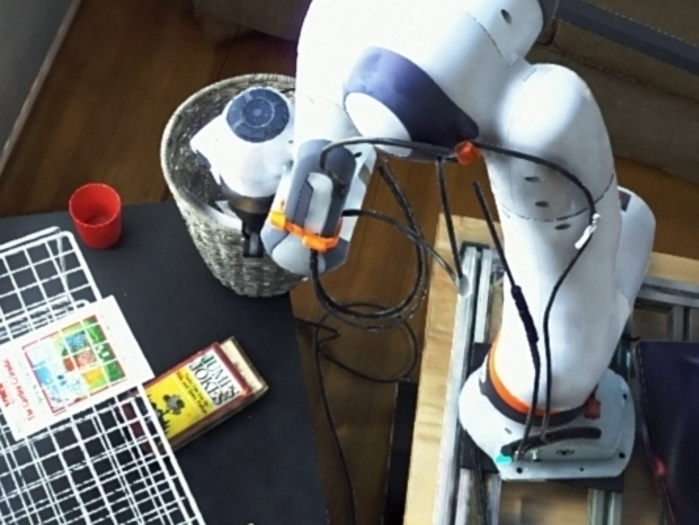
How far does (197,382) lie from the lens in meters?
1.794

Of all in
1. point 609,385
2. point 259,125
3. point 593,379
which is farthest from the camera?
point 609,385

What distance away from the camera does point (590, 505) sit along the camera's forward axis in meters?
1.479

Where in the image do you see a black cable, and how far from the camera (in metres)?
[319,370], 2.333 metres

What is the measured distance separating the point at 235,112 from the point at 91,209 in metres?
0.677

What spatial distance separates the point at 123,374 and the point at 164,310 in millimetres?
281

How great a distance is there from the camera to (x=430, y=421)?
152.9cm

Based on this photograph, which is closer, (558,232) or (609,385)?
(558,232)

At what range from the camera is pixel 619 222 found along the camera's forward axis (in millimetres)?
1085

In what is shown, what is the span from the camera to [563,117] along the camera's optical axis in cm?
96.1

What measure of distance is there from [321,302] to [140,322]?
2.056 feet

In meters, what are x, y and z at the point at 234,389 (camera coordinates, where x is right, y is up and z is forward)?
(-0.172, -0.189, 1.791)

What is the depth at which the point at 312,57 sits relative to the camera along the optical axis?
42.71 inches

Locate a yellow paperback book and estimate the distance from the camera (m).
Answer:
(211, 389), 1.789 m

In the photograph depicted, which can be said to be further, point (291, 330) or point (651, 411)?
point (291, 330)

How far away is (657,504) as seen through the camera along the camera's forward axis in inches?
59.04

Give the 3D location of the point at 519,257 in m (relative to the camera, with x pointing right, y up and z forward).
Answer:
(0.157, 0.004, 1.095)

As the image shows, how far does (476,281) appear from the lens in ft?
5.237

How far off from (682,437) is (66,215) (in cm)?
102.9

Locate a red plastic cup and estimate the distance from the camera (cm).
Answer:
[105,230], 186.2 cm
